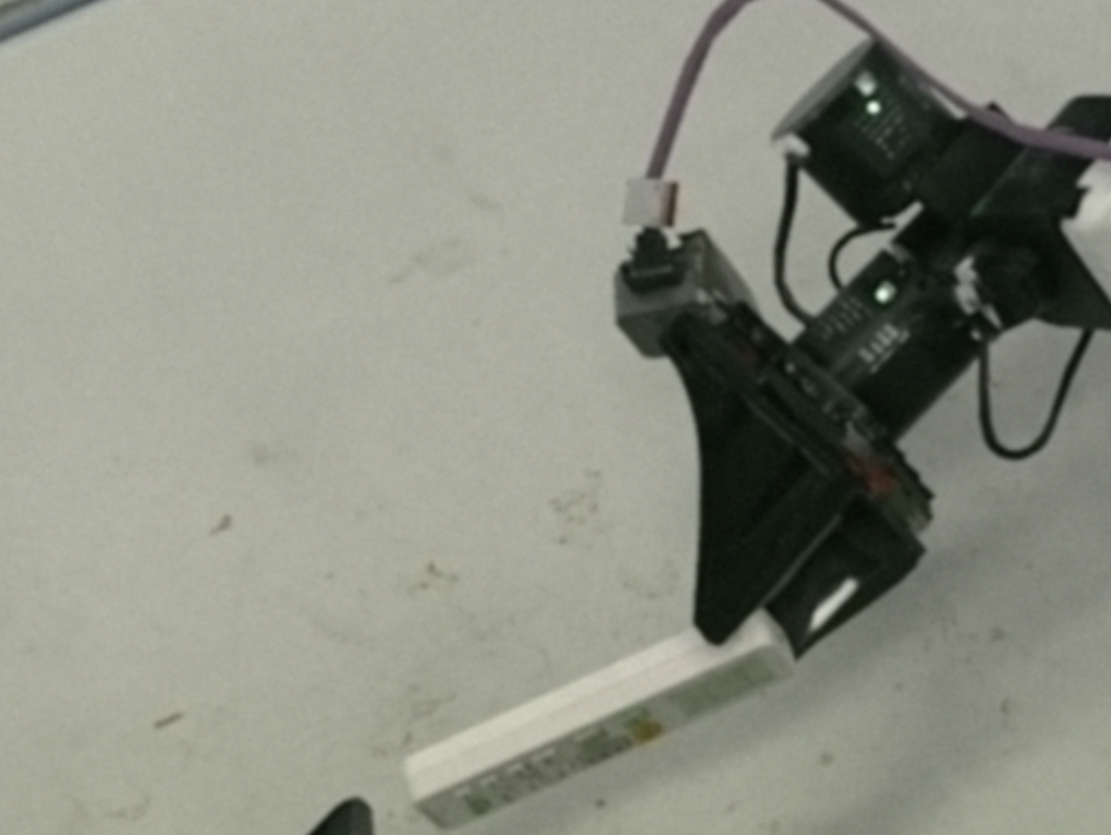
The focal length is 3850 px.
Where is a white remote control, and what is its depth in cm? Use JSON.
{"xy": [481, 780], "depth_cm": 143.5}
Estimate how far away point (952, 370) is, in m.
1.472
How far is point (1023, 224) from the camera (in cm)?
139.0
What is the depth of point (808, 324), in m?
1.475
